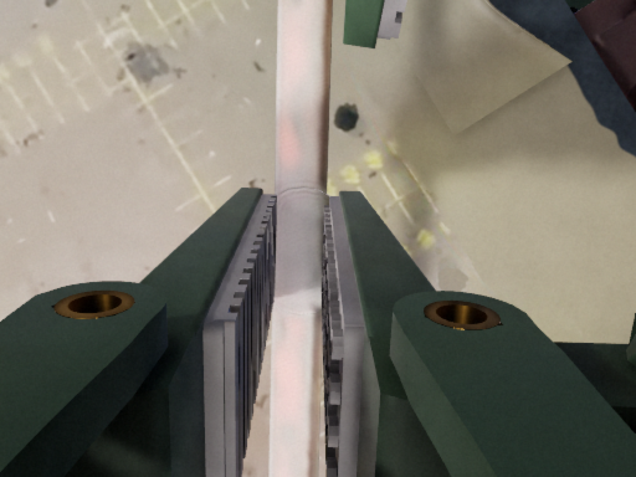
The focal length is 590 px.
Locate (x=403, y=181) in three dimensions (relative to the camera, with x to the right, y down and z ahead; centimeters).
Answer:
(3.3, -2.2, 22.9)

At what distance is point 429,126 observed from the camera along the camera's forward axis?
9.00 inches

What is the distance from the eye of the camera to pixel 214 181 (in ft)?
0.753

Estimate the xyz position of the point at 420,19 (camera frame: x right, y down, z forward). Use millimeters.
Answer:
(39, -84, 226)

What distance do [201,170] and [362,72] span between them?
72 millimetres

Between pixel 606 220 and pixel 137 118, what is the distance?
0.186 metres

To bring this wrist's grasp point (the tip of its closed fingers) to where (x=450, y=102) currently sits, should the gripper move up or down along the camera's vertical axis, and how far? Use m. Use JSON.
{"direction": "up", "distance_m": 0.054}

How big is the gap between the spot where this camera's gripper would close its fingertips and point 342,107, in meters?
0.119

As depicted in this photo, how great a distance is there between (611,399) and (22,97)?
238 millimetres

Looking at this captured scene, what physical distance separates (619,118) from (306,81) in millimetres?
161

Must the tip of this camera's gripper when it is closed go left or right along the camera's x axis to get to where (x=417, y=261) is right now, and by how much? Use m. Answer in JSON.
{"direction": "right", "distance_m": 0.043}

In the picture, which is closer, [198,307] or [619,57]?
[198,307]

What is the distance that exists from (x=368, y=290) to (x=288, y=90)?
0.066 m

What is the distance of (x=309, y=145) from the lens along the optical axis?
12.2 centimetres

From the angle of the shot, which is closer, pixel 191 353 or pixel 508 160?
pixel 191 353

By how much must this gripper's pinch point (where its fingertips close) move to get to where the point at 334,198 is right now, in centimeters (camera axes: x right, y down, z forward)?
(0.7, -1.0, -0.3)

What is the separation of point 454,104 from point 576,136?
0.161 ft

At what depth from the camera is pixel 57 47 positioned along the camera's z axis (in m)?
0.228

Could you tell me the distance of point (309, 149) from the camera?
0.399ft

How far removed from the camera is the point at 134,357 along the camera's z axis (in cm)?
4.1

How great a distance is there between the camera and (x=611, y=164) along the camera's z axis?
0.752ft

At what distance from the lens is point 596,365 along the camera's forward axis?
0.162 ft

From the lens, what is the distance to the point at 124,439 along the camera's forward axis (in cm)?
4.4

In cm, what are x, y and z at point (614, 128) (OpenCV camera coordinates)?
(11.4, -4.2, 22.9)

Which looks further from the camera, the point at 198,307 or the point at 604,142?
the point at 604,142
